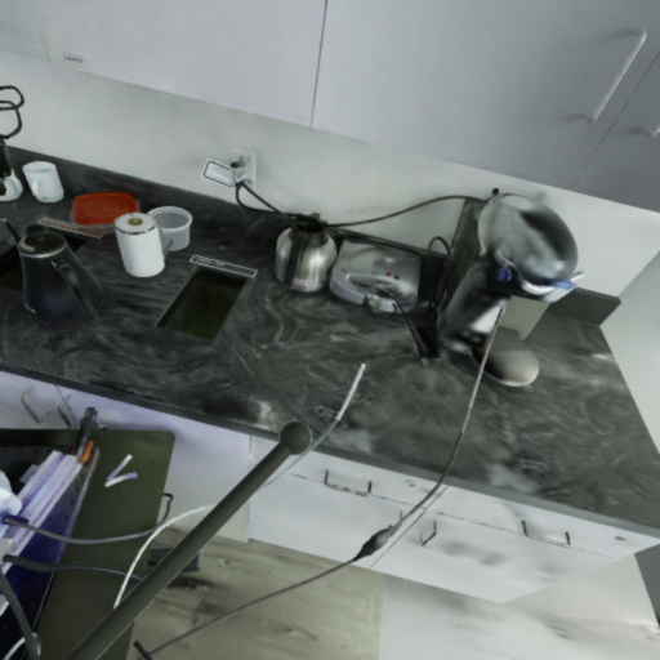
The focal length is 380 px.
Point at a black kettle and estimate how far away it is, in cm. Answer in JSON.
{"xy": [58, 289], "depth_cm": 78.2}
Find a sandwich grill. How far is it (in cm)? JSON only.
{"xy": [375, 266], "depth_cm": 100.8}
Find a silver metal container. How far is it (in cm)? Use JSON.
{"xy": [299, 263], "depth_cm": 95.8}
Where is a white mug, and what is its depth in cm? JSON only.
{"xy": [44, 178], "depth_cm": 107.4}
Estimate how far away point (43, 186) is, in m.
1.08
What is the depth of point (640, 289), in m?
1.07
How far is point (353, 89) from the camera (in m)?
0.57
